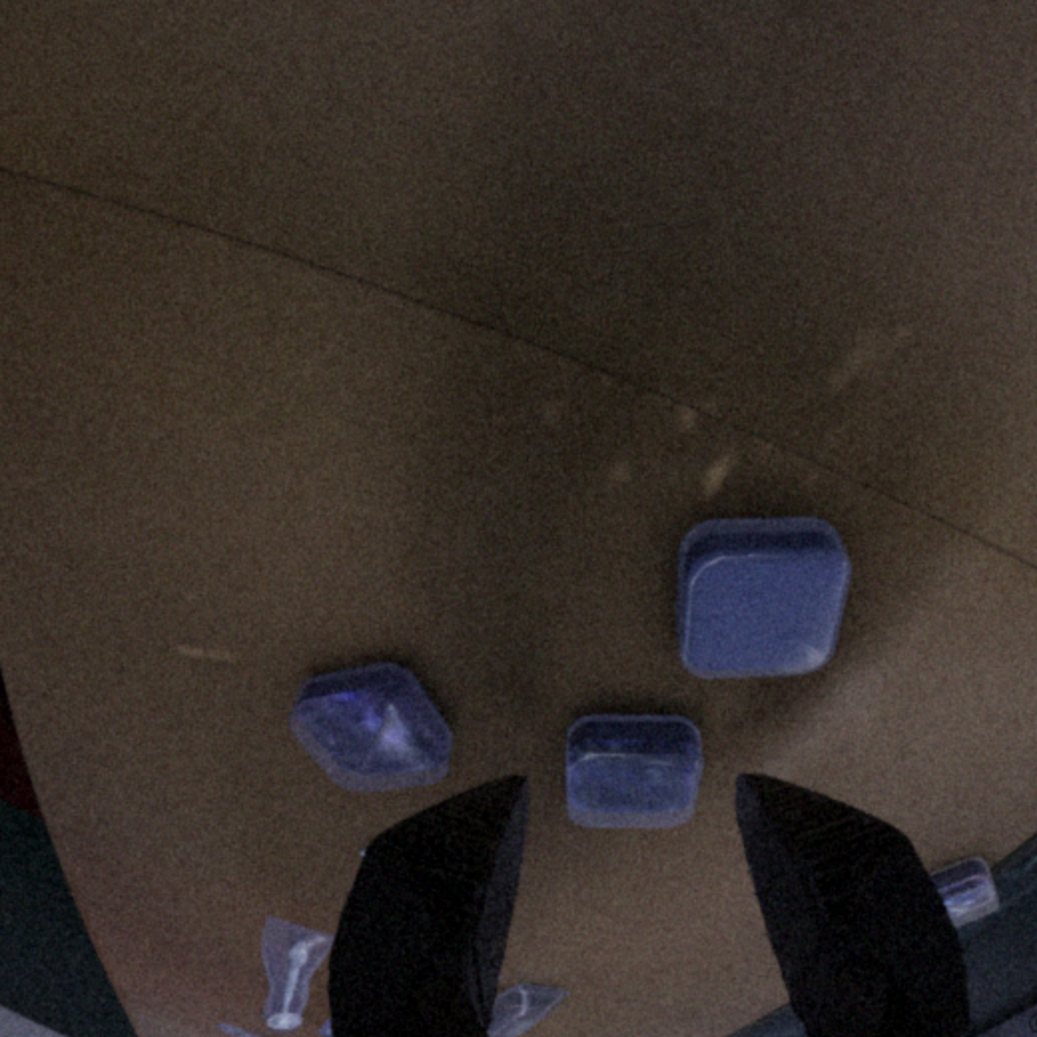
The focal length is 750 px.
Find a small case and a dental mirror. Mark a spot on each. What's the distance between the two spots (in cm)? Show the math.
Small case: pixel (762, 601), depth ≈ 15.1 cm
Dental mirror: pixel (298, 950), depth ≈ 28.0 cm
Difference across the image ≈ 24.3 cm
Depth difference = 28.0 - 15.1 = 12.9 cm
Total distance = √(difference across the image² + depth difference²) = √(24.3² + 12.9²) = 27.5 cm
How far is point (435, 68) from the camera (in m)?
0.106
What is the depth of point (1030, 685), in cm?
19.0
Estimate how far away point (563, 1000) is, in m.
0.321
